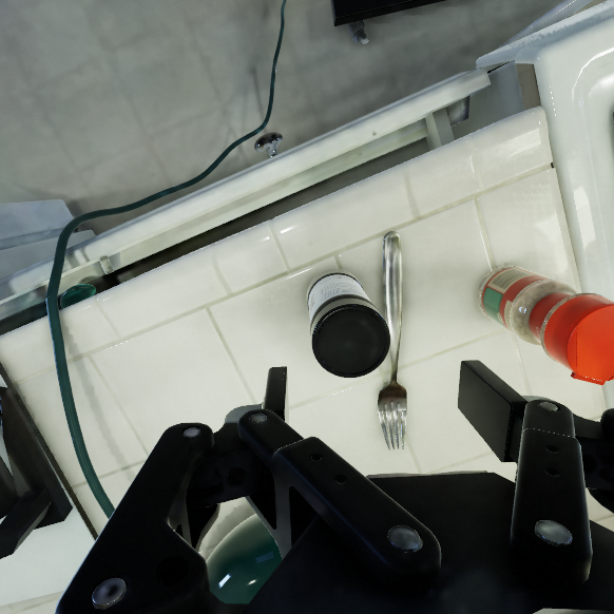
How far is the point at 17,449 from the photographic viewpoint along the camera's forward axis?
0.338 metres

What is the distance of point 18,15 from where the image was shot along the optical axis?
106.0 cm

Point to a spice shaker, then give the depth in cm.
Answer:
(592, 336), 22.0 cm

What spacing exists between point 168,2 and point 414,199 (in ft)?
3.641

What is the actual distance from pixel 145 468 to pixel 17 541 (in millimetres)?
324

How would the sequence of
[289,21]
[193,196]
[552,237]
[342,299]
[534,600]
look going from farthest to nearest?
[289,21] → [193,196] → [552,237] → [342,299] → [534,600]

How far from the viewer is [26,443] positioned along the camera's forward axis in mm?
338

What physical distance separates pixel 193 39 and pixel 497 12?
78.3 centimetres

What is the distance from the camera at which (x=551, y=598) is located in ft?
0.217

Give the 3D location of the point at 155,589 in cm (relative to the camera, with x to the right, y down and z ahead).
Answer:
(-2.5, 4.6, 6.6)

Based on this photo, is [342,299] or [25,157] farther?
[25,157]

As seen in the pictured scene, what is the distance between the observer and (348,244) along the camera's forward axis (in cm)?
32.0

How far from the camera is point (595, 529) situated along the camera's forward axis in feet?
0.266

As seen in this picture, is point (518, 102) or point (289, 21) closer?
point (518, 102)

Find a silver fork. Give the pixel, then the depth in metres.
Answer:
[397, 395], 0.352 metres

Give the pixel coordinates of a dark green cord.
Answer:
(203,174)

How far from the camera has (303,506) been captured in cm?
9.7

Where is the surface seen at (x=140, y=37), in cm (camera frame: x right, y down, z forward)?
(-43.2, -69.9, 108.1)

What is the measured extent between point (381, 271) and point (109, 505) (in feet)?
0.935

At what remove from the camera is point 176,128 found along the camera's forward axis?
1.141 meters
